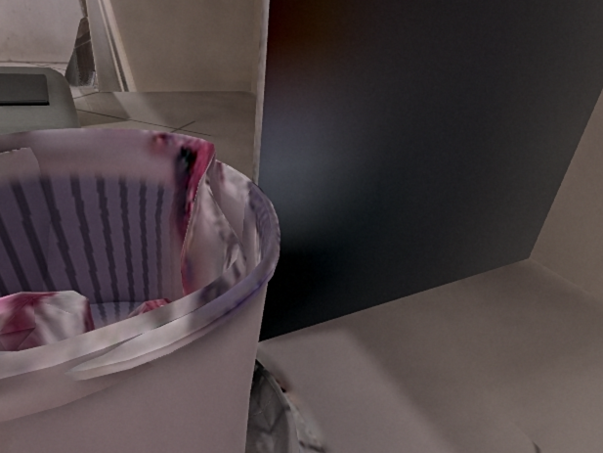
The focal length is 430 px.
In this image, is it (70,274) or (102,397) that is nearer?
(102,397)

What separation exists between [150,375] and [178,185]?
0.19 meters

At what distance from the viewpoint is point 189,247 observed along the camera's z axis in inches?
12.06

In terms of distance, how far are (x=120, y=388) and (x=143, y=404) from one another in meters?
0.02

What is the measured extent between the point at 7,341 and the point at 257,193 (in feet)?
0.59

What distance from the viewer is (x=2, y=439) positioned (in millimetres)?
193

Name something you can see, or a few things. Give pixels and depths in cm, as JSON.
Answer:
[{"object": "waste basket", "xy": [89, 284], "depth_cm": 38.6}]

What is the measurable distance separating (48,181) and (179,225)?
11.2 cm

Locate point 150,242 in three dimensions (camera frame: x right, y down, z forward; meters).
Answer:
(-0.131, 0.014, 0.375)

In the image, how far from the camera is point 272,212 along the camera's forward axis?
0.941 ft

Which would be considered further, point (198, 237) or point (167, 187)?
point (167, 187)

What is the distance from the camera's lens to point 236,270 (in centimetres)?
24.2

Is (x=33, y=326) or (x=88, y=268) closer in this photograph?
(x=33, y=326)

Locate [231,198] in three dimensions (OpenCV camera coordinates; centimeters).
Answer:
(-5.3, -2.1, 31.9)

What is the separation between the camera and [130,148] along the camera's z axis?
0.36 m

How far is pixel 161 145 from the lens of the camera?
35.7 centimetres

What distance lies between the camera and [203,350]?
21.4cm

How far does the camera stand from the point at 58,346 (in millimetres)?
155
